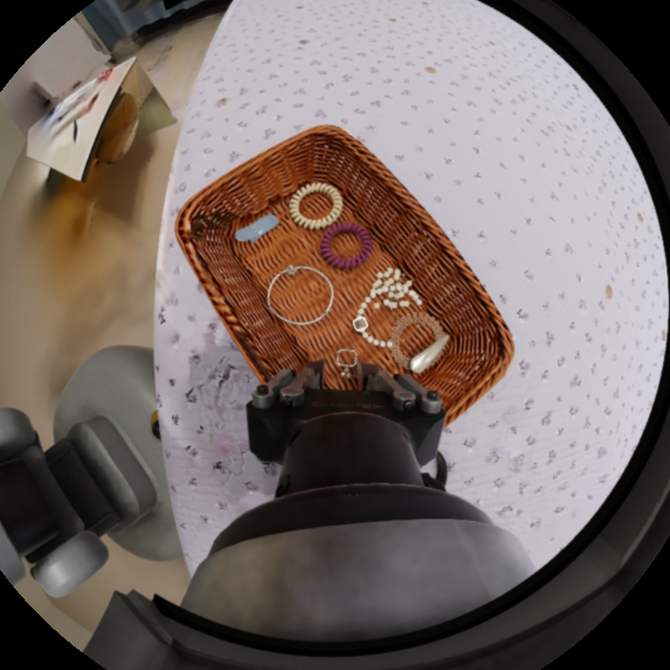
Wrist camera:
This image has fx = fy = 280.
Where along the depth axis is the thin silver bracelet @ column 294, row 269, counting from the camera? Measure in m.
Roughly 0.256 m.
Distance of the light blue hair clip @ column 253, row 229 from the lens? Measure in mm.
Roughly 252 mm.
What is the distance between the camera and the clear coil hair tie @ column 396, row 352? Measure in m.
Roughly 0.255 m.
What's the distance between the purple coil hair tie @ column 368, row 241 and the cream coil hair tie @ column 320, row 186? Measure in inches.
Roughly 3.3 in.
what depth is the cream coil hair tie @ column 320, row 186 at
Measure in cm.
Roughly 26.5 cm.
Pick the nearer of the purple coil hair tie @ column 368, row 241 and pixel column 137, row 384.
The purple coil hair tie @ column 368, row 241.
